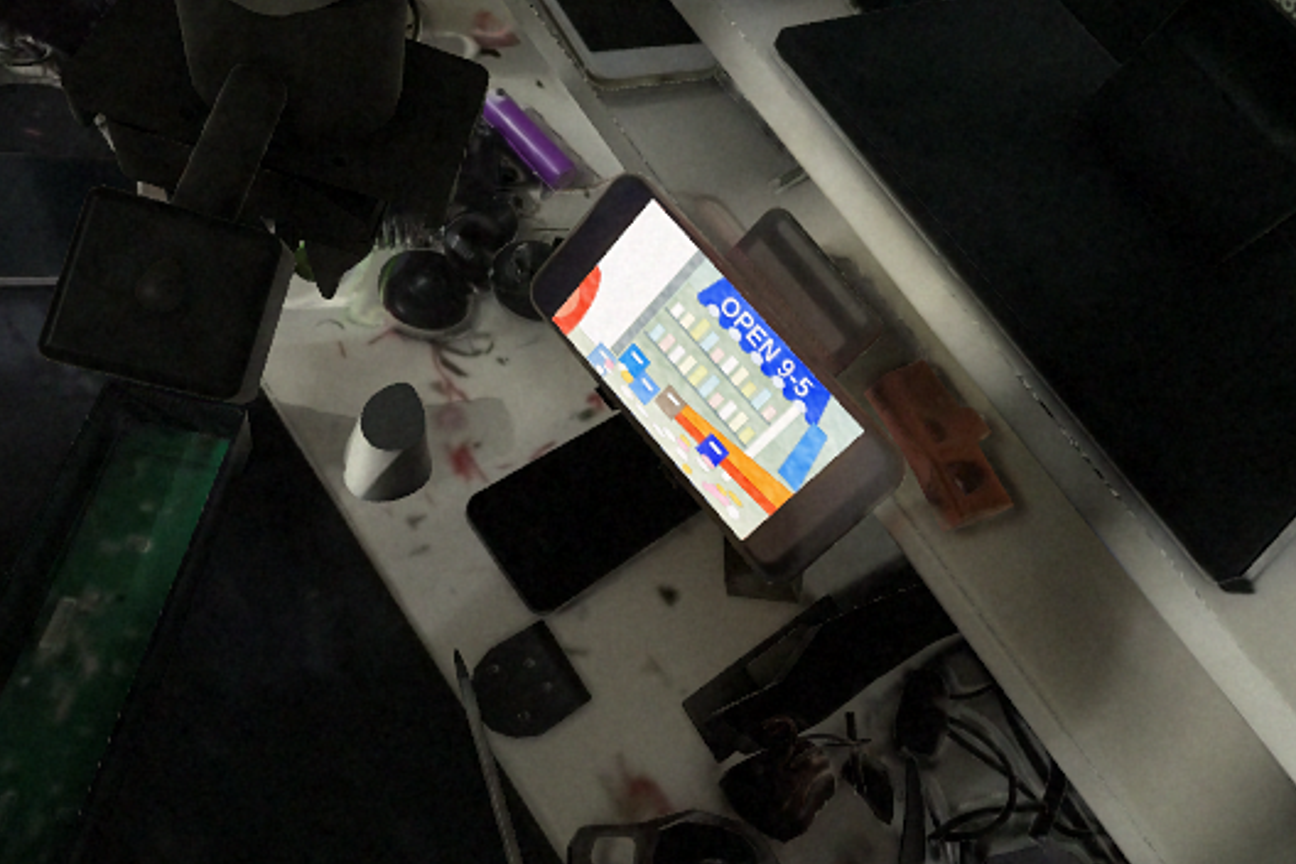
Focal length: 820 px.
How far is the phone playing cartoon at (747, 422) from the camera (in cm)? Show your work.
Physical size ≈ 16.6 cm
Opposite edges: (571, 230), (848, 532)
Size in the image = √((848 - 571)² + (532 - 230)²) = 410 px
Depth = focal length · physical size / size in the image = 820 · 16.6 / 410 = 33.2 cm
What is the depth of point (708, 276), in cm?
32.1
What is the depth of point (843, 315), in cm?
31.3
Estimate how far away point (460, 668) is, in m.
0.339
